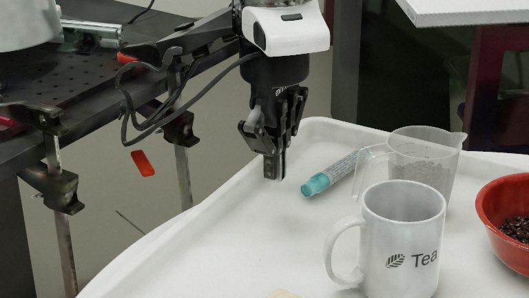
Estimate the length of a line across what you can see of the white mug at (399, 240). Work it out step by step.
Physical span ≈ 11.0 cm
Edge pixels: (327, 232), (442, 245)
Span in pixels = √((442 - 327)² + (245 - 232)²) = 116 px
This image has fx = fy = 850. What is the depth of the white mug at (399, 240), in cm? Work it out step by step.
Depth = focal length × physical span / span in pixels = 850 × 11.0 / 116 = 80.6 cm
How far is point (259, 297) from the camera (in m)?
0.84
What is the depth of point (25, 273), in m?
1.27
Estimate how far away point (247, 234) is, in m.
0.94
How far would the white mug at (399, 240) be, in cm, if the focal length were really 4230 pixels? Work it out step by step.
Depth = focal length × physical span / span in pixels = 4230 × 11.0 / 116 = 401.1 cm
